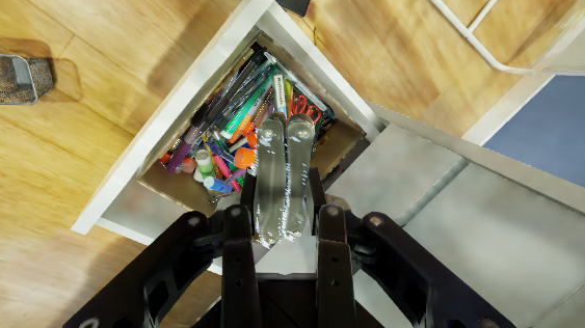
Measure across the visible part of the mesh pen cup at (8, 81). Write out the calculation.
Actual size ~ 10.2 cm
Endpoints: (8, 53), (8, 104)
Apparent size = 104 - 53 = 51 px
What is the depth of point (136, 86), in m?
0.661
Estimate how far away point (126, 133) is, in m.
0.699
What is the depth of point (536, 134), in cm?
86.0
